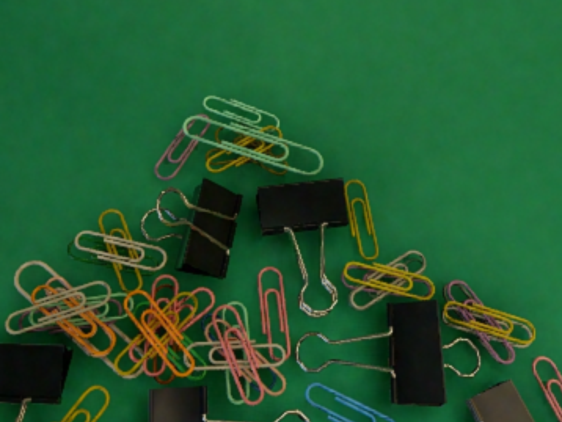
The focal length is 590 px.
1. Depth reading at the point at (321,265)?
Around 18.0 cm.
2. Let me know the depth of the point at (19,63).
Around 20.3 cm.
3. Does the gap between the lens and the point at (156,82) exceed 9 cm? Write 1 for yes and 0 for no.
1
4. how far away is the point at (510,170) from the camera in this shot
Around 20.0 cm.
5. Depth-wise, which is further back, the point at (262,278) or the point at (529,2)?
The point at (529,2).
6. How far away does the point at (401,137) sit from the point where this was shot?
Around 20.2 cm.
